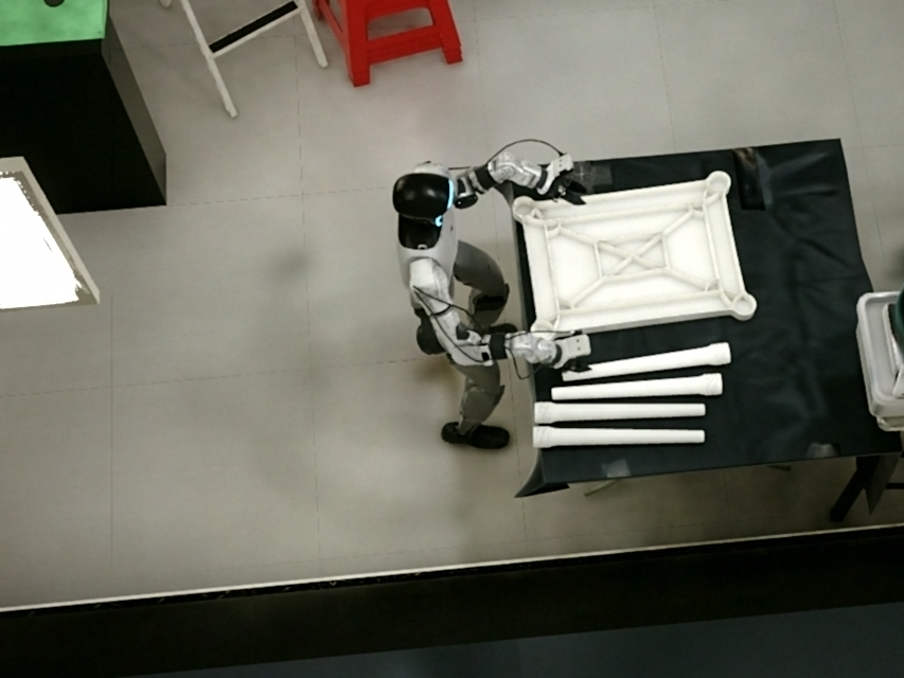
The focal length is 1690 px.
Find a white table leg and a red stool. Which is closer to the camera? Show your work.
White table leg: pixel (716, 352), depth ≈ 430.0 cm
Red stool: pixel (350, 36), depth ≈ 531.7 cm
Comparison: 430.0 < 531.7
Closer to the camera: white table leg
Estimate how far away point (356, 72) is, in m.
5.49
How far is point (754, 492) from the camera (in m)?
5.01
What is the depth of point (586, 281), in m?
4.43
